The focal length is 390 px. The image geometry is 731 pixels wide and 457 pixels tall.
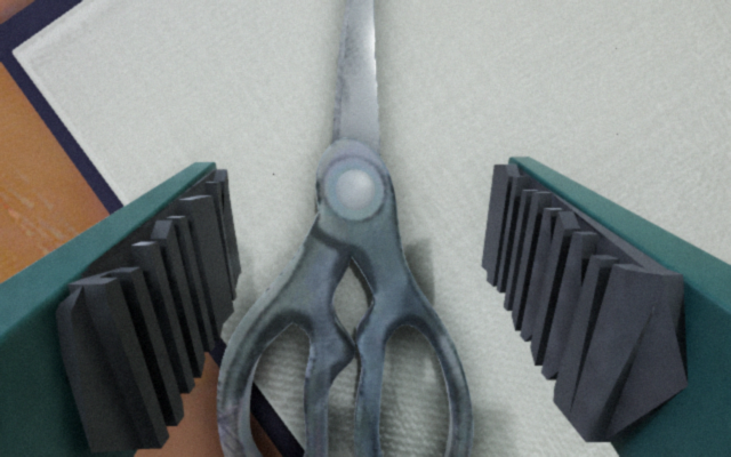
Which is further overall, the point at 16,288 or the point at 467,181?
the point at 467,181

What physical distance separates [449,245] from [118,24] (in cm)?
13.0

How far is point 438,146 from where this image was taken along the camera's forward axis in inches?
5.17

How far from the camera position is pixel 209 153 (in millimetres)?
130

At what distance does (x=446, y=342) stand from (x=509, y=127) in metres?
0.074

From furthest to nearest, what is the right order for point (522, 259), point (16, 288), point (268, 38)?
point (268, 38), point (522, 259), point (16, 288)

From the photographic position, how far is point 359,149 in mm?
120

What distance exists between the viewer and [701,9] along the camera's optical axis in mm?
129

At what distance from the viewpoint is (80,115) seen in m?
0.128

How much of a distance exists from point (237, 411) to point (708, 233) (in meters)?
0.170

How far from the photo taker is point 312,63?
12.8 centimetres

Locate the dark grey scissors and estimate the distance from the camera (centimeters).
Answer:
(344, 185), 12.0 centimeters

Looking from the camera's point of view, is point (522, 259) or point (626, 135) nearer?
point (522, 259)

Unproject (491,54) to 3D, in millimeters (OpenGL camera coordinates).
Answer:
(42, 57, -129)

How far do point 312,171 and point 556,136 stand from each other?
0.272 ft

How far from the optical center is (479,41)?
5.07 inches

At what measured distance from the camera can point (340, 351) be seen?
12.5cm

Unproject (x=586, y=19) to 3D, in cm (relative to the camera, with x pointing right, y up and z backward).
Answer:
(7.3, 6.9, -12.9)
